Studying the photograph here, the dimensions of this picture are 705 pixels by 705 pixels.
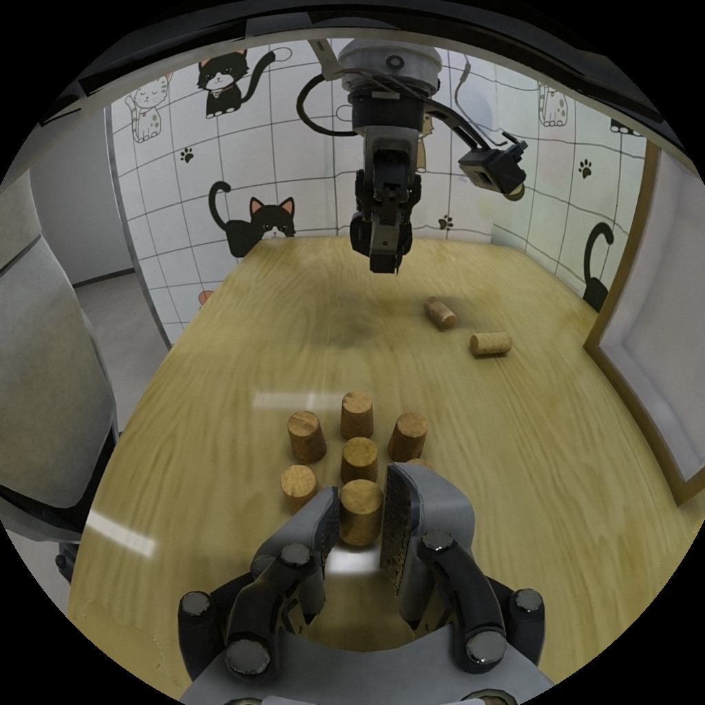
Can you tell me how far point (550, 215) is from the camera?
1.268 feet

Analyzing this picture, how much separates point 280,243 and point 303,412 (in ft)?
1.452

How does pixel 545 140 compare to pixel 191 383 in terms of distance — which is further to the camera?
pixel 545 140

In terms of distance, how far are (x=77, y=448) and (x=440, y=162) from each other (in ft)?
2.200

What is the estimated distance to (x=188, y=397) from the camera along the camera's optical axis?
19.3 centimetres

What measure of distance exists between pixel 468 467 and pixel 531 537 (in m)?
0.065

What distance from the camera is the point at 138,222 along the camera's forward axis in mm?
477

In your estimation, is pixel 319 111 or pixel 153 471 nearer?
pixel 153 471

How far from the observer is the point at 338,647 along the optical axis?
7.2 cm

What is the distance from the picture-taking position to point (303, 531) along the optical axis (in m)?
0.073

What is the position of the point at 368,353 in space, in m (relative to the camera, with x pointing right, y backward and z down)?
(0.014, -0.236, 0.001)

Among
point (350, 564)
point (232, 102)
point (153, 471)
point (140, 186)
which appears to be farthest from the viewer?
point (140, 186)

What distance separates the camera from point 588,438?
0.154 metres

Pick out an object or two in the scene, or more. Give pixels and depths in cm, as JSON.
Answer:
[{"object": "brown cork", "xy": [307, 428], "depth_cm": 14.0}]

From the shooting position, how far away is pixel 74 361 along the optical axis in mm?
135

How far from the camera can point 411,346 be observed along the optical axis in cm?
24.3

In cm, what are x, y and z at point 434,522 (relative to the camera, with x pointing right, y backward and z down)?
(2.3, -6.3, 4.8)

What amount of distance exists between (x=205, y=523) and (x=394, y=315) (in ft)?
0.828
